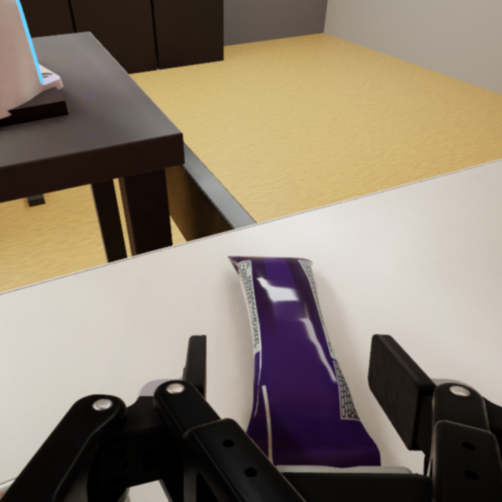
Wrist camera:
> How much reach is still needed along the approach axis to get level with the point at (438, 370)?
2.7cm
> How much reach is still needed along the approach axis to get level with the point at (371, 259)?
10.0cm
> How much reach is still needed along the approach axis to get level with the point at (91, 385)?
2.3cm
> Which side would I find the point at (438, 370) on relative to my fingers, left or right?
right
